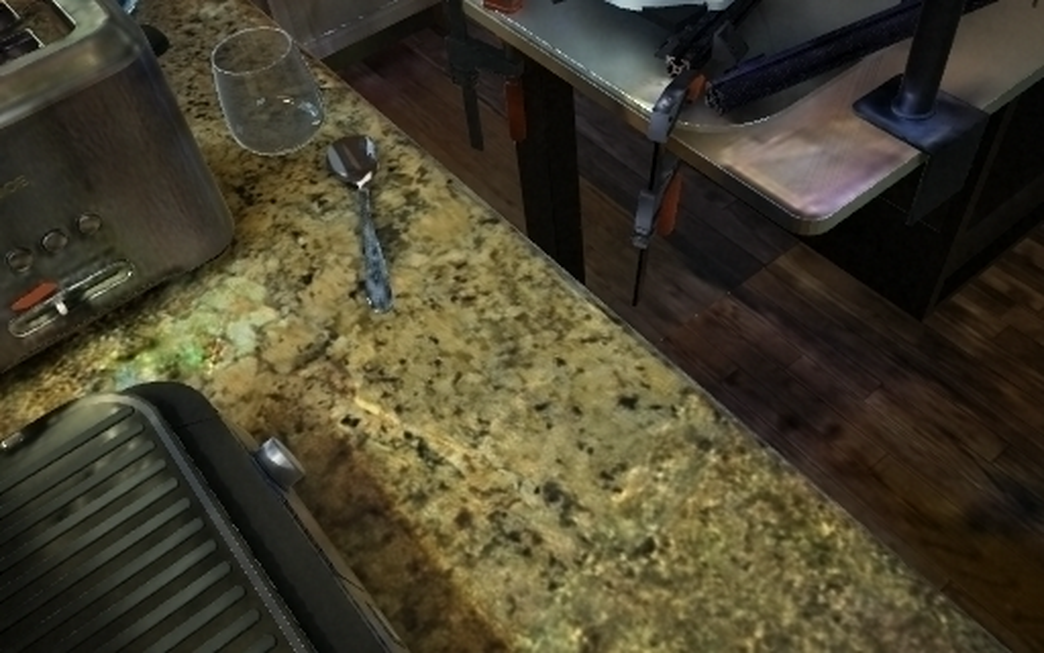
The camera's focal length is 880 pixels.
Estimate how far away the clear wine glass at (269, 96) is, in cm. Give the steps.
Real size: about 10.8 cm
Edges: (247, 28), (288, 152)
Apparent size = sqrt((288 - 247)^2 + (152 - 28)^2) = 131 px
Distance = focal length * real size / apparent size = 880 * 10.8 / 131 = 72.5 cm
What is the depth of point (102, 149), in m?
0.566
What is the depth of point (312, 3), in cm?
219.4
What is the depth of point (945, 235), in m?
1.053
